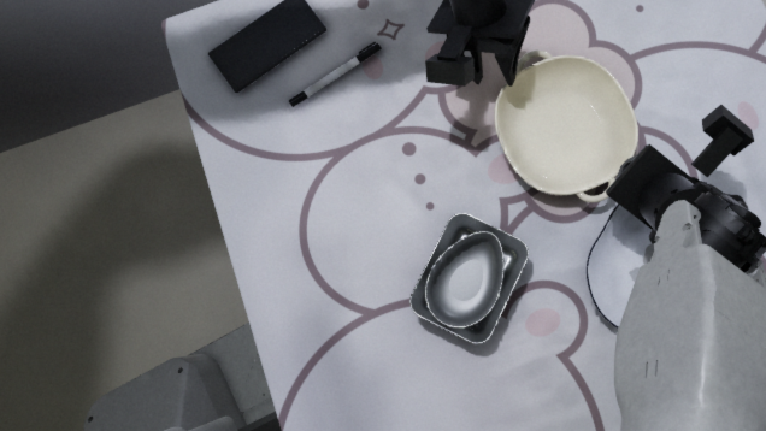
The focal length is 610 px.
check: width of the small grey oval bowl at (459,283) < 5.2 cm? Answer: No.
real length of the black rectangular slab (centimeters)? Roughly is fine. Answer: 15
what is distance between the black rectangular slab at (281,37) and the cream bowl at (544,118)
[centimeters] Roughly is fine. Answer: 37
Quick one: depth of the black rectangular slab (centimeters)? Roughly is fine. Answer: 82
